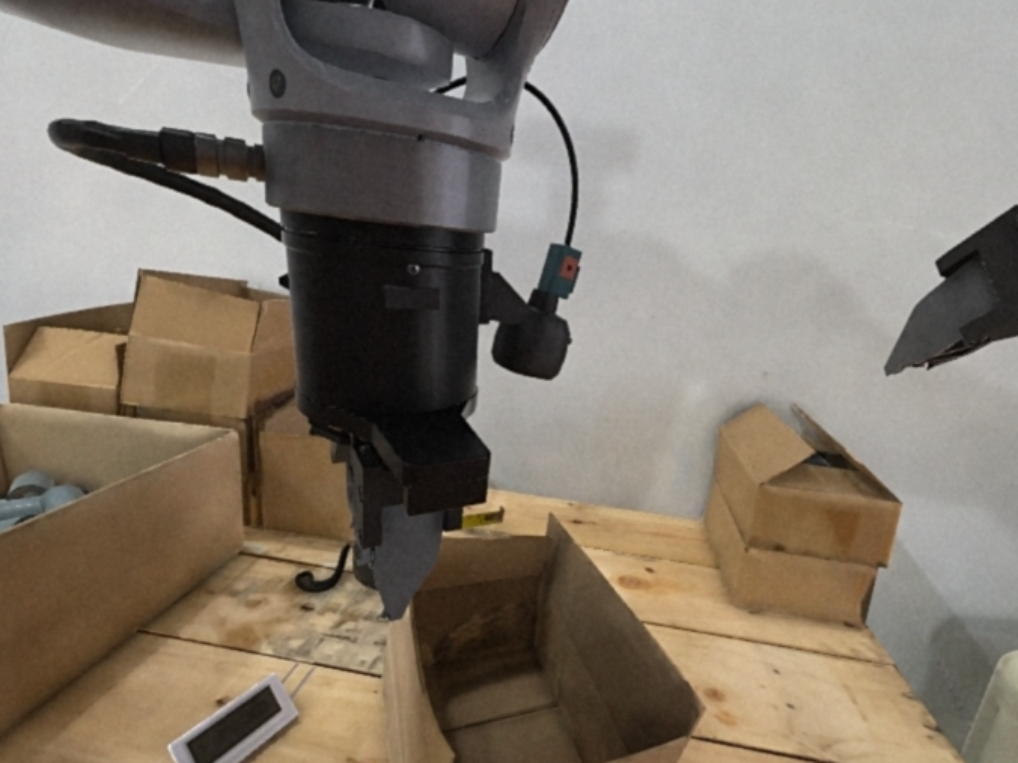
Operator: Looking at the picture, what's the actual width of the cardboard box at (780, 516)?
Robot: 18.4cm
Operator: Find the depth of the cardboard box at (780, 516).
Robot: 46.6cm
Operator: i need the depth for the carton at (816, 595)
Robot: 48.0cm
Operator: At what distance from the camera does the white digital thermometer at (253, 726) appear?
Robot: 31.0cm
